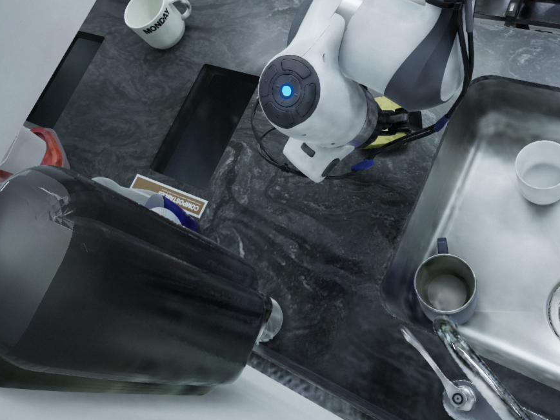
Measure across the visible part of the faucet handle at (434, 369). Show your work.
Actual span ≈ 11.6 cm
Edges: (399, 325), (463, 405)
Span in the image = √((463 - 399)² + (405 - 325)²) = 102 px
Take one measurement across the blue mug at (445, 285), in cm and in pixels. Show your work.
Actual span ≈ 9.4 cm
Edges: (421, 306), (469, 265)
Span in the image = √((469 - 421)² + (306 - 265)²) = 63 px
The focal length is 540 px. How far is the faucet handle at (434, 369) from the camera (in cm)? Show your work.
Depth = focal length · actual span / span in the image = 540 · 11.6 / 102 = 61.4 cm
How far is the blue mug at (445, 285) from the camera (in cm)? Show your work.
Depth = focal length · actual span / span in the image = 540 · 9.4 / 63 = 80.6 cm
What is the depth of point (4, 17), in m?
0.436
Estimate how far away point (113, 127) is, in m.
1.097
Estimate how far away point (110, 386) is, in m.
0.343
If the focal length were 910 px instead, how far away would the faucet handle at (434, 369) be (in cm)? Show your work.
Depth = focal length · actual span / span in the image = 910 · 11.6 / 102 = 103.5 cm
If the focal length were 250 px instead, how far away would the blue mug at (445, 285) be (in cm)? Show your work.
Depth = focal length · actual span / span in the image = 250 · 9.4 / 63 = 37.3 cm
